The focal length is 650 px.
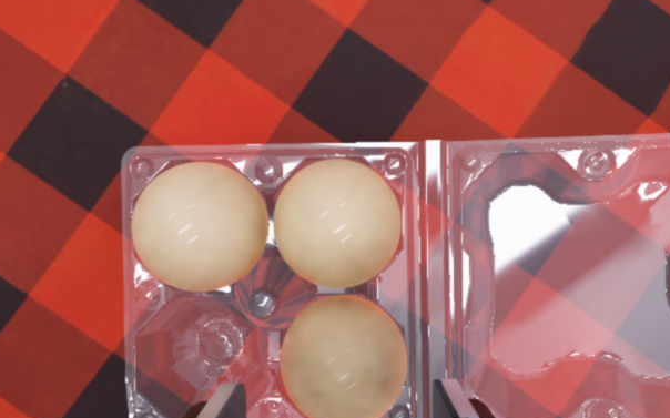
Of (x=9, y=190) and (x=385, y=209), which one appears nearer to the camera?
(x=385, y=209)

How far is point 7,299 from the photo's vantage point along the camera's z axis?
26.7 cm

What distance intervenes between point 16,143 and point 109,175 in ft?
0.129

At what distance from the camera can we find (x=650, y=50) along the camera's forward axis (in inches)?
10.44

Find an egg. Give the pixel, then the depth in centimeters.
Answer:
[345, 352], 20.1 centimeters

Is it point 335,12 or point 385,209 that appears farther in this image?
point 335,12

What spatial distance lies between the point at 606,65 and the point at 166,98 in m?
0.180

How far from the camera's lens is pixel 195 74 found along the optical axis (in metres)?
0.265

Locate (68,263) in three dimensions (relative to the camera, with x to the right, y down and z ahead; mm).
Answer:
(-107, 22, 267)

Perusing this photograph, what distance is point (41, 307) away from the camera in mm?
267

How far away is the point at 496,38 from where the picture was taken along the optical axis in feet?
0.870

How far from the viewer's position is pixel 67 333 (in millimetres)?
267

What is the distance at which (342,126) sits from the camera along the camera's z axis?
26.6 cm

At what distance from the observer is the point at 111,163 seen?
26.6cm

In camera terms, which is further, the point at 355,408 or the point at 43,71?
the point at 43,71

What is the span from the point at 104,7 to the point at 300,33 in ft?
0.259

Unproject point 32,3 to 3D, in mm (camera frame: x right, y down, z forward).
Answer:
(-121, -82, 265)

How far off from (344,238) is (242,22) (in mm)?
116
